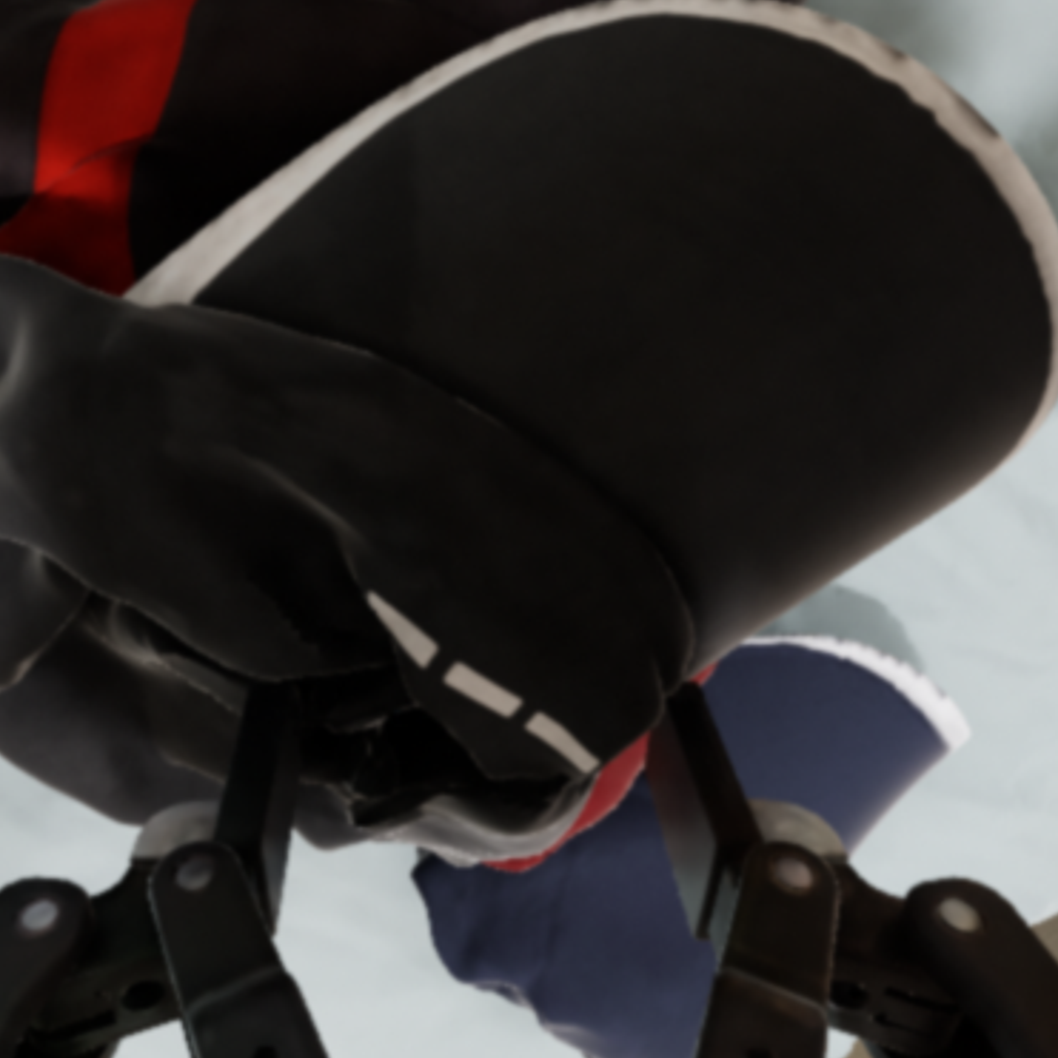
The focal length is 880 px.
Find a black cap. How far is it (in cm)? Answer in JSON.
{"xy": [574, 383], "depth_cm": 12.0}
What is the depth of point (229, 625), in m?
0.144
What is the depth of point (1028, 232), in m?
0.122
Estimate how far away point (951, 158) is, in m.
0.120
